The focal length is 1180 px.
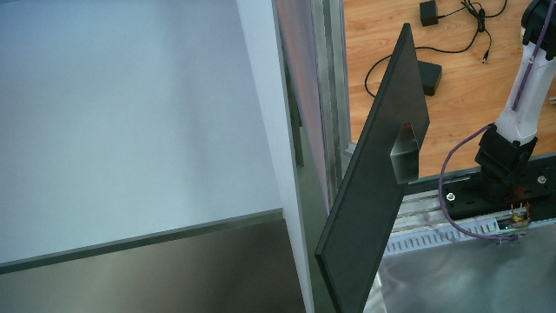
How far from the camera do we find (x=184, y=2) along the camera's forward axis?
2649mm

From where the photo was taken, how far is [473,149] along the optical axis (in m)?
2.315

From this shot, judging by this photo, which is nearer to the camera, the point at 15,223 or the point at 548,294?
the point at 548,294

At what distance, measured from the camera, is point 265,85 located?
197.3 centimetres

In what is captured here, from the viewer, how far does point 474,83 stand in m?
2.421

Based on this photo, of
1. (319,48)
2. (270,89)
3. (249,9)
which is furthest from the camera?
(249,9)

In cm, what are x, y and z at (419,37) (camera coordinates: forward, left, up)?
(251.6, -30.1, 25.2)

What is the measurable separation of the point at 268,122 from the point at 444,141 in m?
0.405

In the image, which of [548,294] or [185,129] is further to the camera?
[185,129]

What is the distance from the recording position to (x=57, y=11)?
266.6 cm

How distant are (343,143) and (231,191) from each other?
771mm

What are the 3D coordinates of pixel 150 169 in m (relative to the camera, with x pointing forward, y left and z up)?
(2.356, 0.254, -0.027)

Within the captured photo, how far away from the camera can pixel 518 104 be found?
2.058 m

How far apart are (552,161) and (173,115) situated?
76.9cm

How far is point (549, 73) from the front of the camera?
201.8 cm

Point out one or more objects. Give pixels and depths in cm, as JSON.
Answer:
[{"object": "black power adapter box", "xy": [432, 16], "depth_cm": 250.8}, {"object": "small adapter cable", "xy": [480, 12], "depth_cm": 253.3}]

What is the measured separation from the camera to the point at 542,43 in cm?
200.0

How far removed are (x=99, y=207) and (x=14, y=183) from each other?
0.193 m
